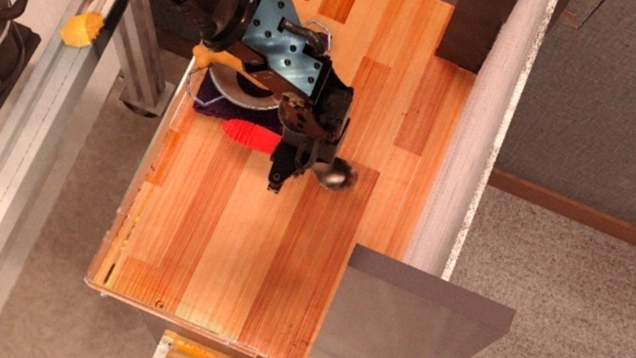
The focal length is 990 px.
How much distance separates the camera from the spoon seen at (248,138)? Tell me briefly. Looks like 88.5 cm.
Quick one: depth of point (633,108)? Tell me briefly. Estimated at 115.1 cm.
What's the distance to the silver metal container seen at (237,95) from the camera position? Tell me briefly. Maybe 92.1 cm.
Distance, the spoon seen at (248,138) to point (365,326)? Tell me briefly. About 34.0 cm apart.
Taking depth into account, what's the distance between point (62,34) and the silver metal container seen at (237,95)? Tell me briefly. Best guess: 18.4 cm.
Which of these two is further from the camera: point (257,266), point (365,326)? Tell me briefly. Point (257,266).
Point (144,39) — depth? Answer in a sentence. It's about 123.8 cm away.
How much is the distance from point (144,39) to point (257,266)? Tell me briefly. About 46.1 cm, straight-line.
